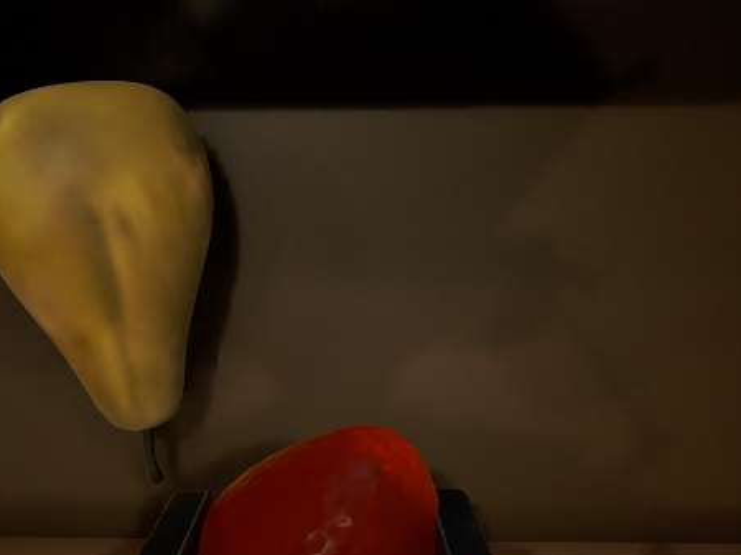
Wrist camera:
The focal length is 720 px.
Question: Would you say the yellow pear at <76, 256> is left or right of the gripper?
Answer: left

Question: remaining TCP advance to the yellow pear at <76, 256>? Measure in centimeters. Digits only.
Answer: 5.8

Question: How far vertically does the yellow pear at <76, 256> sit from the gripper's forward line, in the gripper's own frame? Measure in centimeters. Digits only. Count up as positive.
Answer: +4.6

